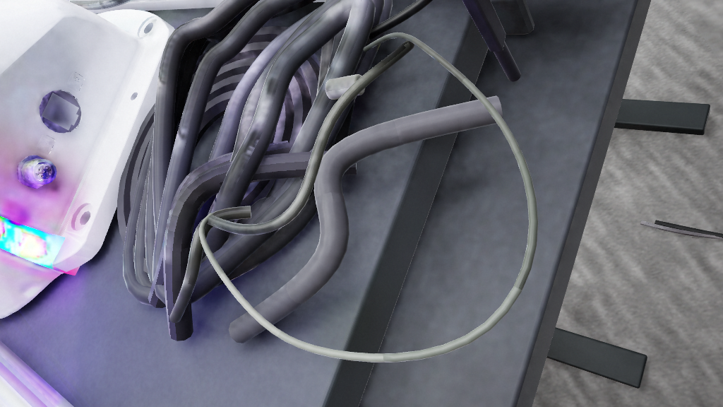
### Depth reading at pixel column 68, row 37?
0.307 meters

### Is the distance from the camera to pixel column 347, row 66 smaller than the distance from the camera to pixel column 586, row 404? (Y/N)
Y

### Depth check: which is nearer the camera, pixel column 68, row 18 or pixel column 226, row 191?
Pixel column 226, row 191

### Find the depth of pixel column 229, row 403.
0.224 meters

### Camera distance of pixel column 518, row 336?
0.204 meters

